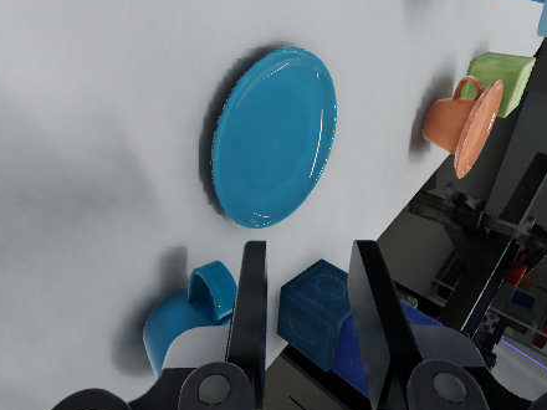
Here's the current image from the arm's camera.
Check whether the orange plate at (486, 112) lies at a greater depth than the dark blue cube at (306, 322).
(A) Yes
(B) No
(A) Yes
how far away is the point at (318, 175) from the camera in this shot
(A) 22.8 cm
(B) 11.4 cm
(A) 22.8 cm
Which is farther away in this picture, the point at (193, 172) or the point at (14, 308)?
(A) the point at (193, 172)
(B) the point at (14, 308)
(A) the point at (193, 172)
